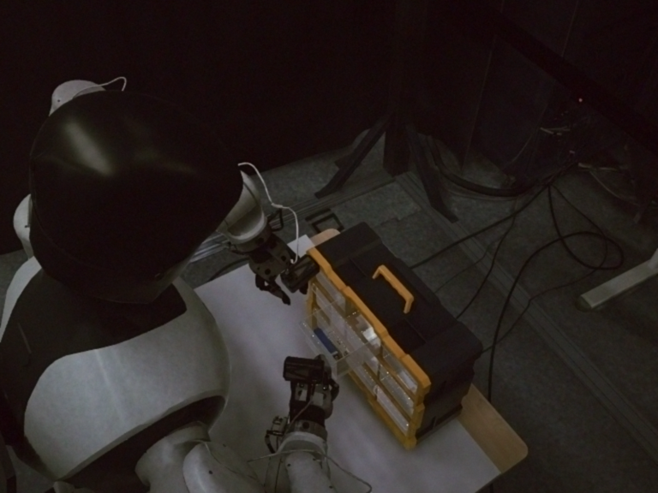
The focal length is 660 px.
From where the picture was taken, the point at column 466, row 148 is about 278 cm away.
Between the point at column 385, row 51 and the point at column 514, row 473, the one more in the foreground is the point at column 514, row 473.
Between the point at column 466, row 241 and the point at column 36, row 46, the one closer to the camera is the point at column 36, row 46.
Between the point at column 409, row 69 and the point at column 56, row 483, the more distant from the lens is the point at column 409, row 69.
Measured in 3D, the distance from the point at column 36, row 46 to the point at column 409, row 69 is 127 cm.
